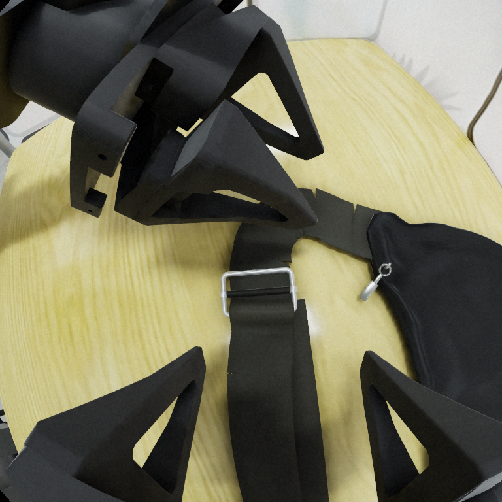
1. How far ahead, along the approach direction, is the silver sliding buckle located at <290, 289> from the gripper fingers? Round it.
~5 cm.
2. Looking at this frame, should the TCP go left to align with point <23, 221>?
Yes.
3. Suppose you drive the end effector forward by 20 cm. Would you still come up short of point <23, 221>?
No.
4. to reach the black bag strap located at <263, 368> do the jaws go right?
No.
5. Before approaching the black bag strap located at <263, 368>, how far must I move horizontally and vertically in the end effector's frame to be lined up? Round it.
Left by 1 cm, then down by 3 cm.
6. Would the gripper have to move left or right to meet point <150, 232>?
Left.
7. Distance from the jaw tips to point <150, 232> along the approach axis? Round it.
~8 cm.
